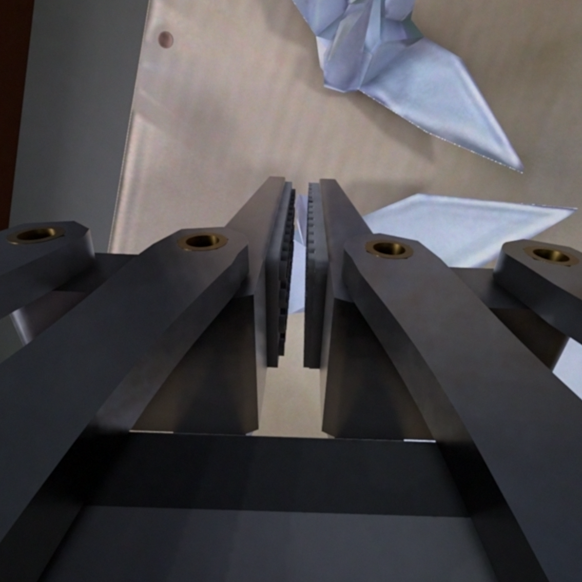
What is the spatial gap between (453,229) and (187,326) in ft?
0.408

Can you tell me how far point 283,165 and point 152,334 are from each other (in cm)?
18.8

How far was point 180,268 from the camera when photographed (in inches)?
1.46

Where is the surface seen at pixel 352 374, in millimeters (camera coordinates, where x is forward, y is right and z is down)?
(46, 8, 11)

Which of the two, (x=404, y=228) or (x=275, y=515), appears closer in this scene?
(x=275, y=515)

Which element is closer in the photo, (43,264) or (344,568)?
(344,568)

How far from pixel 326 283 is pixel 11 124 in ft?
3.541

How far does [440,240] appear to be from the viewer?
13.3 centimetres

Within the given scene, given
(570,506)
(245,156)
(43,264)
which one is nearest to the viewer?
(570,506)

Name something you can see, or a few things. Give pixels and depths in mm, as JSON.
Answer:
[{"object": "origami crane", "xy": [343, 24], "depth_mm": 120}]

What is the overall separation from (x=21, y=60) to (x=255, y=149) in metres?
0.957

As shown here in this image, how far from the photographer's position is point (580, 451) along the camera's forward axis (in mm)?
19

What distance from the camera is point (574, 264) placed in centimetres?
4.0

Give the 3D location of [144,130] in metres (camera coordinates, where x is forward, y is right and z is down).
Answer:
(0.200, -0.081, -0.089)

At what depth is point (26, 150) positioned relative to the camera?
0.869m

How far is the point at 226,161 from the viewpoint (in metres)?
0.201

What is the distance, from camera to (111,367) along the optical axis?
2.4 cm

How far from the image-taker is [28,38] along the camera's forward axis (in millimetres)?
822
